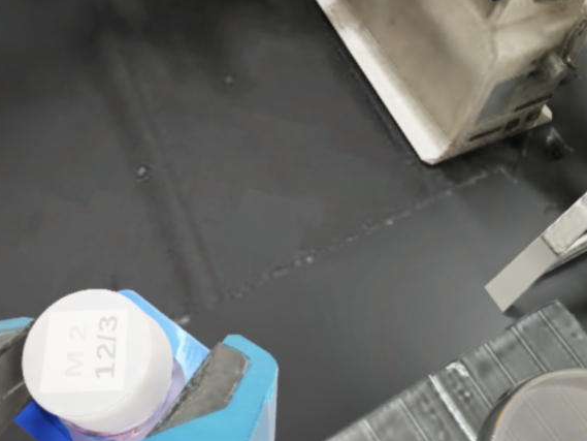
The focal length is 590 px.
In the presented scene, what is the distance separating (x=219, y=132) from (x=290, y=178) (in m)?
0.07

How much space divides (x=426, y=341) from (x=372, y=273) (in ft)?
0.20

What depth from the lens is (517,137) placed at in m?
0.52

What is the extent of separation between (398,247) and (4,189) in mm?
292

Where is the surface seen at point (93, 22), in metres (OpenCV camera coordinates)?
(-0.175, -0.173, 0.514)

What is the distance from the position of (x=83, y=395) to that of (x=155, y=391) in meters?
0.02

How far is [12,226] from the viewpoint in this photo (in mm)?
408

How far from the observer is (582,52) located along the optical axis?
596mm

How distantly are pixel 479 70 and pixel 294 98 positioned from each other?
15.5cm

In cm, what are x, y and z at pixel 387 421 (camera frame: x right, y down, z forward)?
(3.6, 7.7, 22.7)

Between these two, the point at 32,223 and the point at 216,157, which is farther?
the point at 216,157

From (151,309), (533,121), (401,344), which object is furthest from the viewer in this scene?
(533,121)

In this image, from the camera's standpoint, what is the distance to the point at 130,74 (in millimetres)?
490

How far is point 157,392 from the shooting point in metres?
0.19

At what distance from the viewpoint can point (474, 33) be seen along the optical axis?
421 millimetres

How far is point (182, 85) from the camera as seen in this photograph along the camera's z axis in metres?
0.49

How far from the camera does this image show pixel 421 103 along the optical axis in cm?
50.2

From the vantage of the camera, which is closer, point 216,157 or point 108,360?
point 108,360

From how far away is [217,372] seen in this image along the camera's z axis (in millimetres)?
158

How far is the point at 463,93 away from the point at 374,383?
0.23 meters

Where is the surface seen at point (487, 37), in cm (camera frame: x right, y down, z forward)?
(13.5, -12.7, 41.1)

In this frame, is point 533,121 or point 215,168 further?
point 533,121

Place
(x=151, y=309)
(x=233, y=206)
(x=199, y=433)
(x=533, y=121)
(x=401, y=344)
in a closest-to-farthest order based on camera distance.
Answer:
1. (x=199, y=433)
2. (x=151, y=309)
3. (x=401, y=344)
4. (x=233, y=206)
5. (x=533, y=121)
